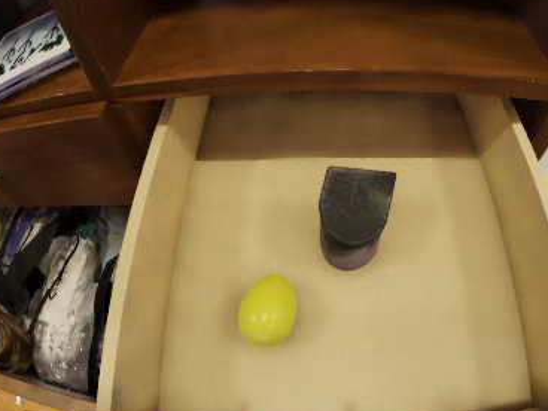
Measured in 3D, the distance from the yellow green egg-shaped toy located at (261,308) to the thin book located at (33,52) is 279 mm.
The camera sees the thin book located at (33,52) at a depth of 229 mm.
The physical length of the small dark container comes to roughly 77 mm.
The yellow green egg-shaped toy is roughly 39 mm across.
